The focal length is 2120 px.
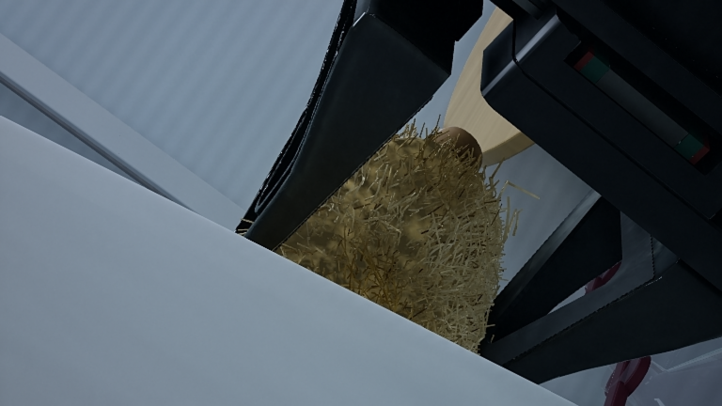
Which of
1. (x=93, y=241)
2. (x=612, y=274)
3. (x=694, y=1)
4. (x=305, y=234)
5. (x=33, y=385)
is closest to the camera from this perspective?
(x=33, y=385)

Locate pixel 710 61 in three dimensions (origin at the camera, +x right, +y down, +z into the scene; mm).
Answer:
(62, -25, 375)

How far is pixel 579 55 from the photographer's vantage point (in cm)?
37.4

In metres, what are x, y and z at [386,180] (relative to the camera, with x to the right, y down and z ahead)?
(0.005, -0.005, 0.442)

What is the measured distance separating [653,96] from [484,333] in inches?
3.17

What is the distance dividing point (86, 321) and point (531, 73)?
11.5 centimetres

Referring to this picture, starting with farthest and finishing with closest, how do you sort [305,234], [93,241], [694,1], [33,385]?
[305,234], [694,1], [93,241], [33,385]

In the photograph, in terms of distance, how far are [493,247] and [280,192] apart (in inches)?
2.48

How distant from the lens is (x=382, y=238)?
1.410 feet

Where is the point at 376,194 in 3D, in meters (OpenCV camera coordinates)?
(0.003, -0.002, 0.434)

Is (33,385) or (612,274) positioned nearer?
(33,385)

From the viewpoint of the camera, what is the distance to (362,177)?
1.438 ft

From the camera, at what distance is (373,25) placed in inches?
14.70

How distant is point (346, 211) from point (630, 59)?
0.251ft

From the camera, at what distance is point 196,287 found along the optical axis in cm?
30.3

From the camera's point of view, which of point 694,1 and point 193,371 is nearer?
point 193,371

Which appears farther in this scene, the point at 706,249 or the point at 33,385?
the point at 706,249

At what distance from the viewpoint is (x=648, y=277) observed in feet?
1.299

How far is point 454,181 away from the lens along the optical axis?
1.482 ft

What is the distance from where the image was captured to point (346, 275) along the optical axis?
1.375 feet

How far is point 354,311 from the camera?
0.322 metres

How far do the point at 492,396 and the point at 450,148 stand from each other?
14.4 centimetres

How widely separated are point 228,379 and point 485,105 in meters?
1.988
